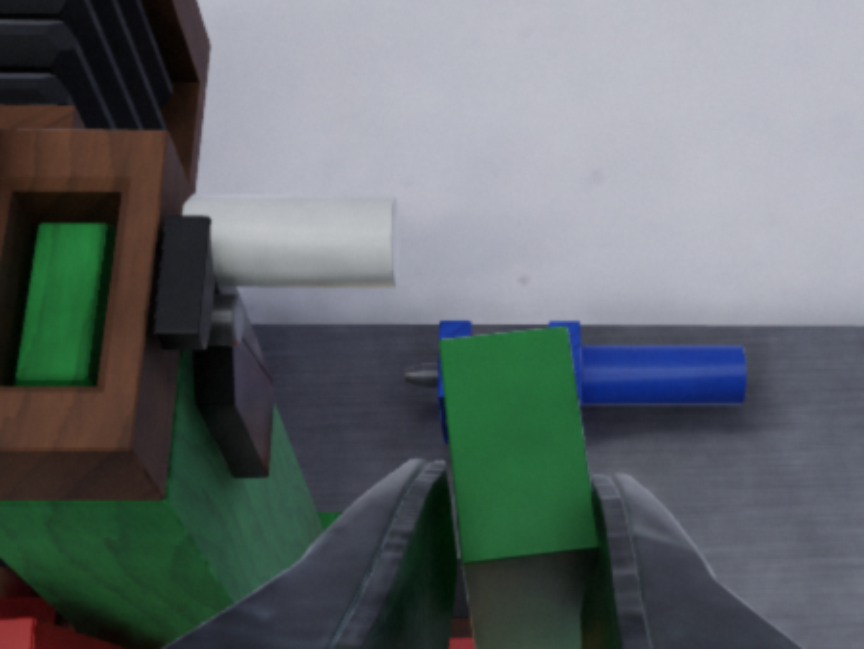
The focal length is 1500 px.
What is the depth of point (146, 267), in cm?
16.6
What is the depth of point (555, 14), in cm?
44.7
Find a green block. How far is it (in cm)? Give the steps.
Pixel: (519, 592)
Edges: (463, 570), (598, 555)
Span in pixels = √((598 − 463)² + (570 − 555)²) = 136 px
Actual span ≈ 1.2 cm
Depth = focal length × actual span ÷ span in pixels = 1500 × 1.2 ÷ 136 = 13.2 cm
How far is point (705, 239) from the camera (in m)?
0.418
